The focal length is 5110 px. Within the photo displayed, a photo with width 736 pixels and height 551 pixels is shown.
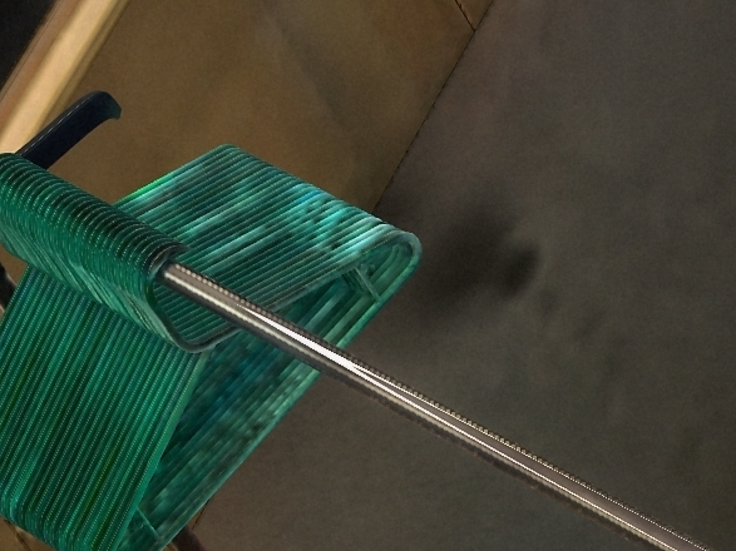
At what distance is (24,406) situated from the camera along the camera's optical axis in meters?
4.519

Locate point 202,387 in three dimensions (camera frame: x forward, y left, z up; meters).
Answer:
(4.537, 0.147, -0.100)

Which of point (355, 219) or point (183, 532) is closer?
point (355, 219)

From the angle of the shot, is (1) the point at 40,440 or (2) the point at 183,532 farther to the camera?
(2) the point at 183,532

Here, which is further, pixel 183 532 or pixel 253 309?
pixel 183 532

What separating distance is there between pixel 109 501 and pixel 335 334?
10.24 inches

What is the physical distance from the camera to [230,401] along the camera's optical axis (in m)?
4.511

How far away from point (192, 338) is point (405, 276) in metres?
0.225

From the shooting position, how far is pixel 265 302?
14.554ft

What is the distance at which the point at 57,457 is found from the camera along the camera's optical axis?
14.678 ft

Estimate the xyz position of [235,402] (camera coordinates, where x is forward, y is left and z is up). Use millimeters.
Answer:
(4507, 117, -112)

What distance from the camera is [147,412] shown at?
441.7 cm

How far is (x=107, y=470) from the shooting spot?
442.9 cm

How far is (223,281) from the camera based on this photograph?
4.476m

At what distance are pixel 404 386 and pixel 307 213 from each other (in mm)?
480

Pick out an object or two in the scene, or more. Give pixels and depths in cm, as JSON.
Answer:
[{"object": "silver clothes rail", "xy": [598, 511], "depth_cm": 393.4}]

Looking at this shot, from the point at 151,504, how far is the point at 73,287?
0.663ft

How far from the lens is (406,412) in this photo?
409.8 cm
